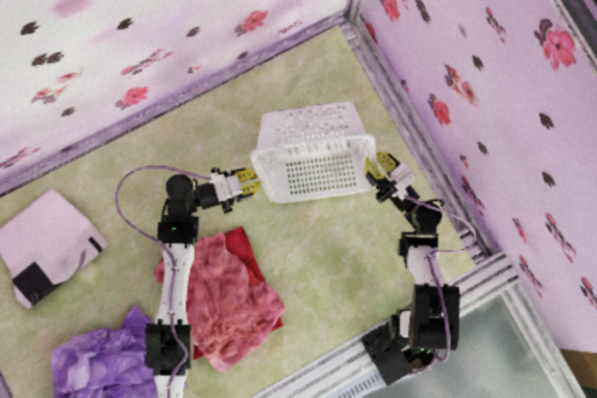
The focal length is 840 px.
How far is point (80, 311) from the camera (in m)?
1.959
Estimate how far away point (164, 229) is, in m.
1.785
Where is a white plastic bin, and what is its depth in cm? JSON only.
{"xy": [299, 149], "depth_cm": 201.3}
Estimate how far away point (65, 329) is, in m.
1.948
